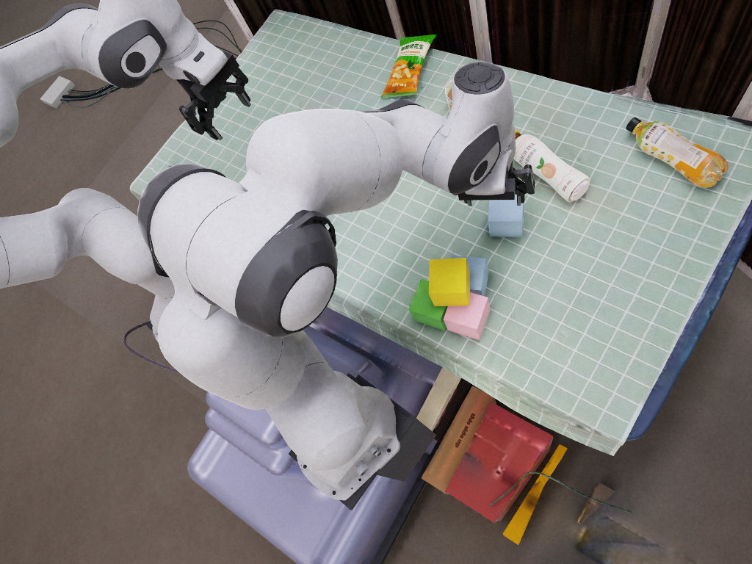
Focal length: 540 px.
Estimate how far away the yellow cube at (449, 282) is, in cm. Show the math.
Physical size ≈ 9.7 cm
Edge pixels: (449, 258), (449, 306)
Size in the image = 306 − 258 = 48 px
Distance = focal length × physical size / size in the image = 540 × 9.7 / 48 = 109.1 cm
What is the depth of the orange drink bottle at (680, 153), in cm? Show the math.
Physical size ≈ 19.6 cm
Edge pixels: (634, 127), (721, 177)
Size in the image = √((721 − 634)² + (177 − 127)²) = 100 px
Distance = focal length × physical size / size in the image = 540 × 19.6 / 100 = 105.8 cm
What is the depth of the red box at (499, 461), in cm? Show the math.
Physical size ≈ 25.0 cm
Edge pixels: (473, 510), (523, 420)
Size in the image = √((523 − 473)² + (510 − 420)²) = 103 px
Distance = focal length × physical size / size in the image = 540 × 25.0 / 103 = 131.1 cm
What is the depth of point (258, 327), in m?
0.47
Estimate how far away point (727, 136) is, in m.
1.12
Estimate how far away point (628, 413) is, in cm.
96.5
